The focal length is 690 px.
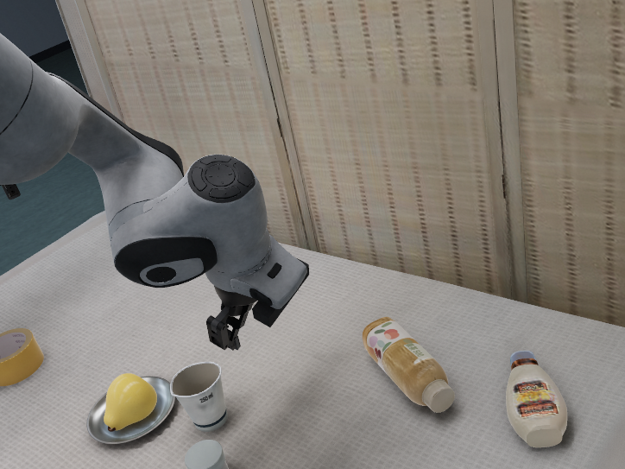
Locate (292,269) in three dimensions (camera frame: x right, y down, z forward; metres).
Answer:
(-0.025, 0.043, 0.849)

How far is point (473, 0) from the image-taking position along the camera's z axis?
1063 mm

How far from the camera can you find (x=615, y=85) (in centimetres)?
104.4

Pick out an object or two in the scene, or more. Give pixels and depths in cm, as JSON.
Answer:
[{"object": "white cup", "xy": [208, 404], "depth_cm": 100.3}, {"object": "yellow tape roll", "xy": [6, 363], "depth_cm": 121.0}, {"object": "juice bottle", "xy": [410, 370], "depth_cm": 97.1}, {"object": "yellow pear", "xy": [121, 394], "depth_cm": 104.7}, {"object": "mayonnaise bottle", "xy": [536, 400], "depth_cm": 90.0}]

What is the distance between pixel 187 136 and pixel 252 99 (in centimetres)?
23.5

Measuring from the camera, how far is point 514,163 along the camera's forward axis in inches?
46.40

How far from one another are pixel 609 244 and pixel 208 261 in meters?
0.76

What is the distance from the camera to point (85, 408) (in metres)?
1.14

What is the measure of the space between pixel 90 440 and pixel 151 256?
0.47m

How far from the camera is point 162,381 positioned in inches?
44.59

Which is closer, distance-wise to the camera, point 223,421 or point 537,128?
point 223,421

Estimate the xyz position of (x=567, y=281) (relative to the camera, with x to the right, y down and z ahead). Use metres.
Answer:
(0.468, 0.086, 1.271)

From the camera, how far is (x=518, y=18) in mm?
1046

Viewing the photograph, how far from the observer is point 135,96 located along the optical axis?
161.6 centimetres

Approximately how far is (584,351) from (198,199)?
626mm

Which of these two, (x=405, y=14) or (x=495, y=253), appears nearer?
(x=405, y=14)

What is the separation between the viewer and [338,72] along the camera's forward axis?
1.28 meters

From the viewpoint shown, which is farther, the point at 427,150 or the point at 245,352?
the point at 427,150
